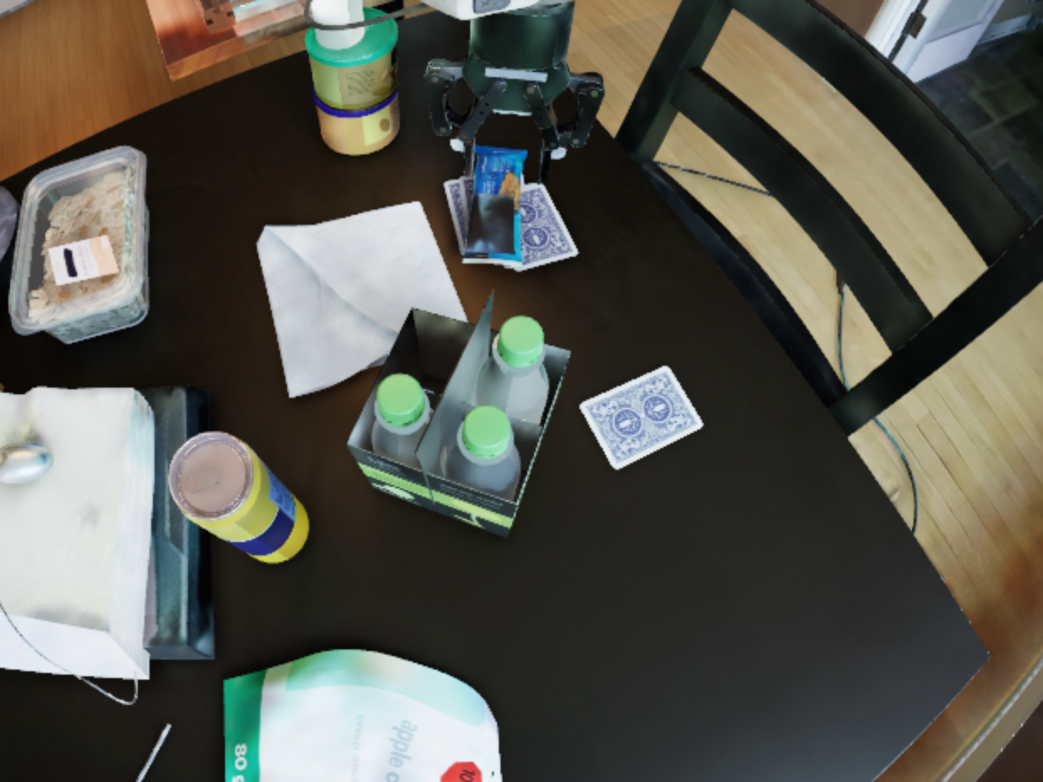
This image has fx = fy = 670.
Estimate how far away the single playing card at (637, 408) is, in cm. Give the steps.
True size ≈ 6.2 cm
Opposite edges: (625, 384), (658, 449)
Size in pixels = √((658 − 625)² + (449 − 384)²) = 73 px
Distance from the camera = focal length × true size / size in pixels = 670 × 6.2 / 73 = 56.9 cm
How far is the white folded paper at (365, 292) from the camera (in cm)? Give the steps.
True size ≈ 16.1 cm
Opposite edges: (272, 313), (448, 275)
Size in pixels = √((448 − 272)² + (313 − 275)²) = 180 px
Distance from the camera = focal length × true size / size in pixels = 670 × 16.1 / 180 = 59.9 cm
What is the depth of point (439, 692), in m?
0.414
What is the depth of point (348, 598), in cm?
44.6
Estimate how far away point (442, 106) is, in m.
0.504
